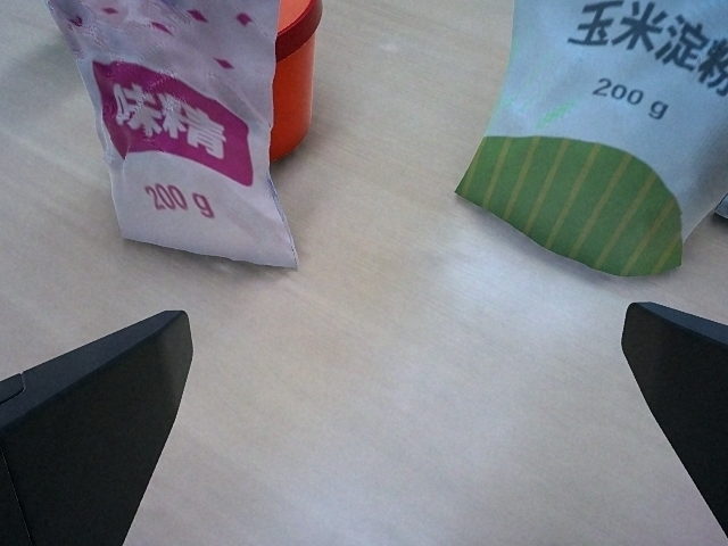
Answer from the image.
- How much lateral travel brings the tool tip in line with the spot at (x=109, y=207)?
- left 17.3 cm
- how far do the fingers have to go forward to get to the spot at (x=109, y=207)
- approx. 25.8 cm
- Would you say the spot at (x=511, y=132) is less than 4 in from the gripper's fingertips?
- no
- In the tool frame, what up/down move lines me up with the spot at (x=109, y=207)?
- down 4.5 cm
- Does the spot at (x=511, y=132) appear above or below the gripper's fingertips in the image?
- above
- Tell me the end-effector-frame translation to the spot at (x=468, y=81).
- right 7.3 cm, up 2.8 cm, forward 34.7 cm
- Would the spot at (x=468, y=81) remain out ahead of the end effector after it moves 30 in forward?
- no
